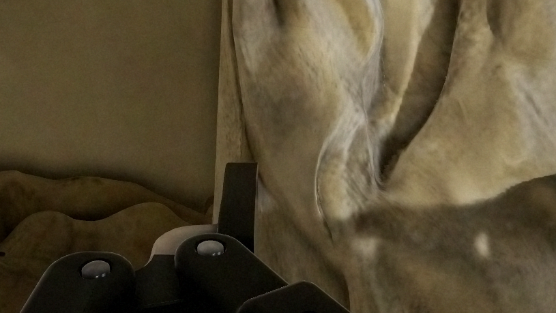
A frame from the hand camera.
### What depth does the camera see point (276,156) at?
Approx. 7.4 inches.

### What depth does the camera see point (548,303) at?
Approx. 6.9 inches.

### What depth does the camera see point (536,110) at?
Approx. 6.6 inches.

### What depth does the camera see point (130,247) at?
Approx. 8.7 inches.

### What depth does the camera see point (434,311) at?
Approx. 7.4 inches.

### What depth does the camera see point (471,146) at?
Approx. 6.8 inches.

